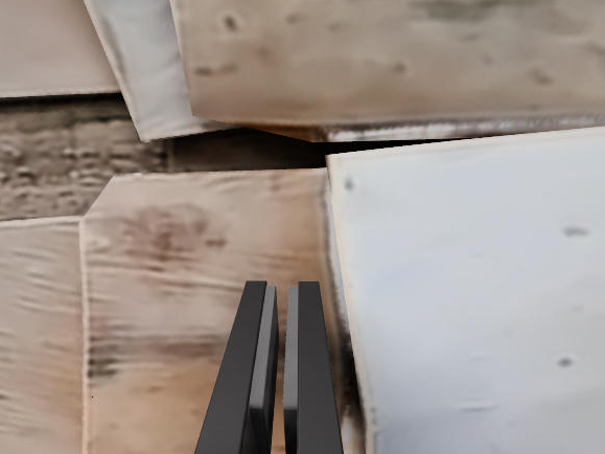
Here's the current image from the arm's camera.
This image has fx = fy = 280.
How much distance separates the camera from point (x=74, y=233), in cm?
11.1 centimeters
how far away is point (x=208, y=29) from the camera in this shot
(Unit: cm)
9.2 centimeters
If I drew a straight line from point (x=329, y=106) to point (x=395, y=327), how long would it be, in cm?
8.3 centimeters
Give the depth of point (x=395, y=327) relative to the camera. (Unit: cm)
9.8 centimeters
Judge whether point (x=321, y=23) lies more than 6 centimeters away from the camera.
yes
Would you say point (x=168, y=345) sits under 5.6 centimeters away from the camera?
no
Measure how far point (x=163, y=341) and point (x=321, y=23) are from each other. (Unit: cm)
13.2 centimeters
